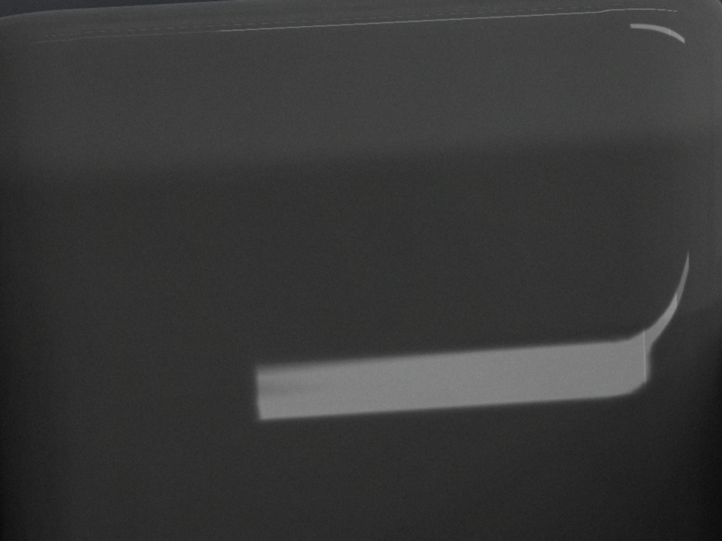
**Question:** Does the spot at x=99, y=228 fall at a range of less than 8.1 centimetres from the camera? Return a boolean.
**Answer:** True

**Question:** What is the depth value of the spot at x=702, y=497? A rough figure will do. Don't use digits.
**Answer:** Five centimetres

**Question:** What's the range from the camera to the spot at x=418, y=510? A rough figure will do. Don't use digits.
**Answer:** Five centimetres

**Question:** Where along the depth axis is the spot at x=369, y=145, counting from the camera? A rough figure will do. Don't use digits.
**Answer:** Five centimetres

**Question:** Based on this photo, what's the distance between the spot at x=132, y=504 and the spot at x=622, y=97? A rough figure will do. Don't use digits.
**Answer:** Four centimetres

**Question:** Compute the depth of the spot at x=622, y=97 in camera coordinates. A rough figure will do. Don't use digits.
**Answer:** Five centimetres

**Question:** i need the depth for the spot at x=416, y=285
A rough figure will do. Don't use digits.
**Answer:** Five centimetres

